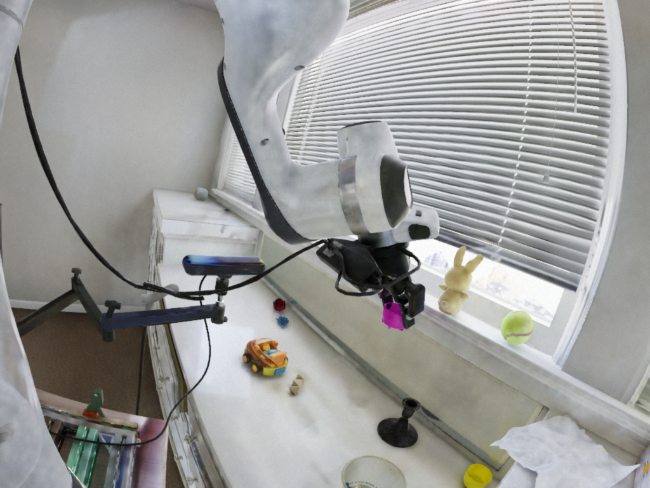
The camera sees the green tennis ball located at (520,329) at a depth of 0.432 metres.
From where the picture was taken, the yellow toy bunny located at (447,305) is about 0.547 metres away.
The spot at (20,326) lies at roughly 0.340 metres from the camera.
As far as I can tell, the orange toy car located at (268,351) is 0.720 metres from the camera.
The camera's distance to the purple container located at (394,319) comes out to 0.515 metres.
